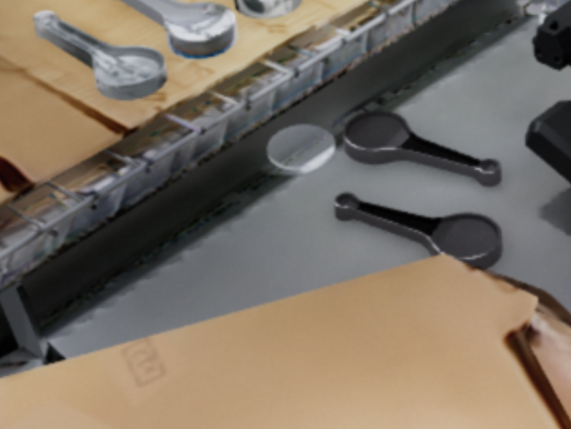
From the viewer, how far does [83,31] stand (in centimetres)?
147.8

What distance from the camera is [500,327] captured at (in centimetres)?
106.0

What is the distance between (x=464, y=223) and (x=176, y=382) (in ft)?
1.51

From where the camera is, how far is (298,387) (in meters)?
1.03

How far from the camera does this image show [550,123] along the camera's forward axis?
4.505ft

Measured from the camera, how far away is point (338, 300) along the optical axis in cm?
109.3

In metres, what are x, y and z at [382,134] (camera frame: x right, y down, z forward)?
(0.080, -0.067, 1.556)

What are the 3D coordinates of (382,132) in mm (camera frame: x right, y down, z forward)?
(80, -68, 1558)

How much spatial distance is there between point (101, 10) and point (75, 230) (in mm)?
238

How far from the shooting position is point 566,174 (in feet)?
4.51

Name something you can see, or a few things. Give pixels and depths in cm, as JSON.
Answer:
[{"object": "connecting rod", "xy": [475, 241], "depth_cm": 144.0}, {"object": "spoon-shaped metal rod", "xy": [128, 70], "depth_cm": 143.5}]

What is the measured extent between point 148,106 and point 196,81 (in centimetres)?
4.5

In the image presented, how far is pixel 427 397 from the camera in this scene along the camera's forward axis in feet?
3.36

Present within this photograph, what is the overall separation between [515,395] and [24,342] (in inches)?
19.33

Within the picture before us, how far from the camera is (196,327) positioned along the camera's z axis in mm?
1088
